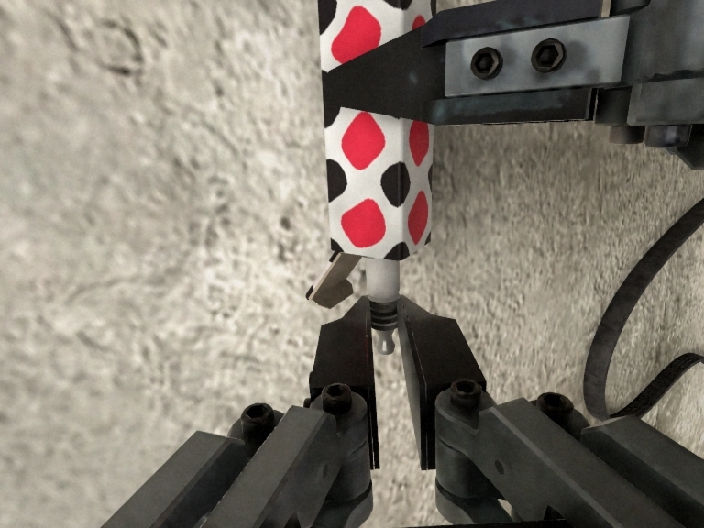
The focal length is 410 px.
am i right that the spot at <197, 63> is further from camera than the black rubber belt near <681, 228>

no

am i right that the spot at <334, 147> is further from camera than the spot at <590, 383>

no

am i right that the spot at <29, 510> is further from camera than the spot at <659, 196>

no

